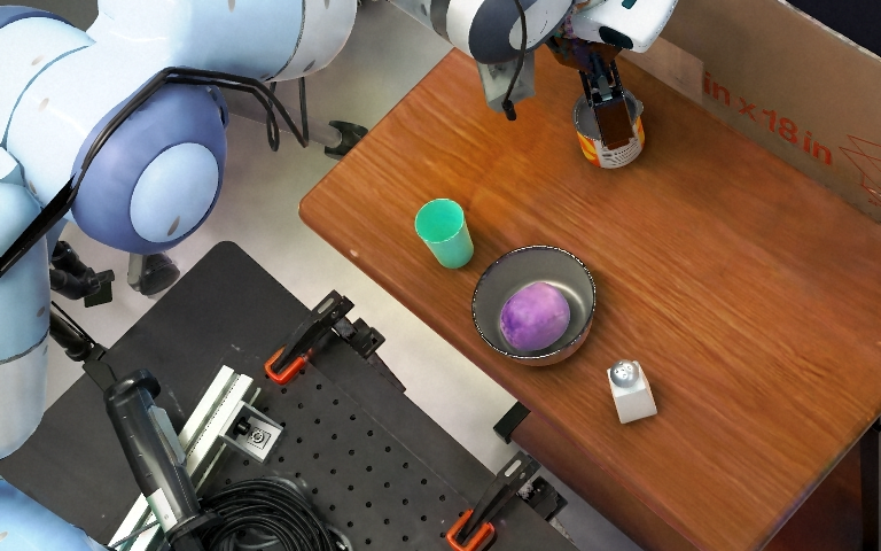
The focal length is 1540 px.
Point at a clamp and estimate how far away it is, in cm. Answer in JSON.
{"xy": [311, 333], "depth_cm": 152.2}
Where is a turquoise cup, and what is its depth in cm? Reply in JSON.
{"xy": [437, 222], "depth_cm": 153.0}
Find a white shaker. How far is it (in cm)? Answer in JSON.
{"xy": [642, 404], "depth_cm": 139.6}
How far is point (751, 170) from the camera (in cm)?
150.8
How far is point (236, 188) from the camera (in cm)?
259.8
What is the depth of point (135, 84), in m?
0.94
